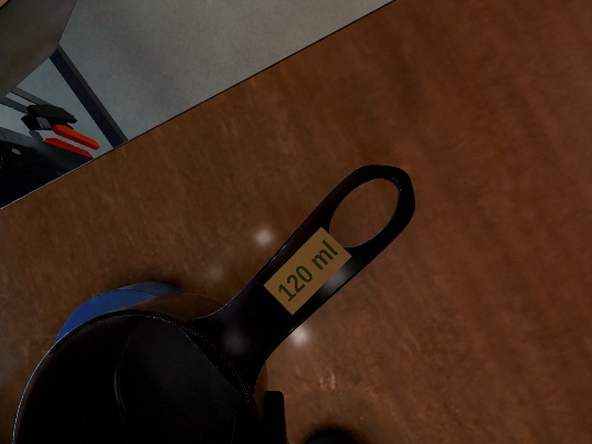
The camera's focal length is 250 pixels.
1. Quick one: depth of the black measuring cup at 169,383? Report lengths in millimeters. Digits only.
111
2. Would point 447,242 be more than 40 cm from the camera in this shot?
nope
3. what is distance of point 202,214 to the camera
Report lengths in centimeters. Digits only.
18.8
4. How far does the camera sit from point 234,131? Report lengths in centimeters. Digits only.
19.0
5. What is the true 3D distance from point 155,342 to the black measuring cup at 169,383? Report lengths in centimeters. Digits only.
1.9
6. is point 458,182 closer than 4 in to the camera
nope
